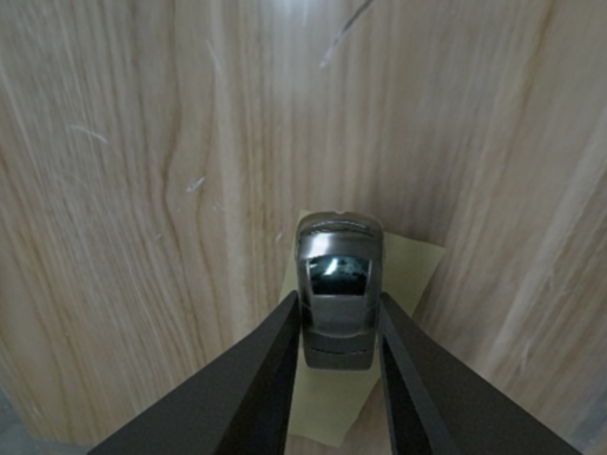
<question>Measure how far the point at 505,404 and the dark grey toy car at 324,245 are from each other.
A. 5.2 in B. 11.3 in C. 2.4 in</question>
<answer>C</answer>
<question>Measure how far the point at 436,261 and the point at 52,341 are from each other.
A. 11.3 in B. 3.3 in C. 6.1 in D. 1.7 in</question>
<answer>A</answer>
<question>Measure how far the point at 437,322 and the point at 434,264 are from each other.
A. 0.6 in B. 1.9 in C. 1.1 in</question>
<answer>B</answer>
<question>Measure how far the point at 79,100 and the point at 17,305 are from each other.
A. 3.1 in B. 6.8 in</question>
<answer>B</answer>
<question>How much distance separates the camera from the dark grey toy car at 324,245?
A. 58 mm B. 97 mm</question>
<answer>B</answer>
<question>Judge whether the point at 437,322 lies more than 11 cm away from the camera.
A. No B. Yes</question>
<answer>B</answer>
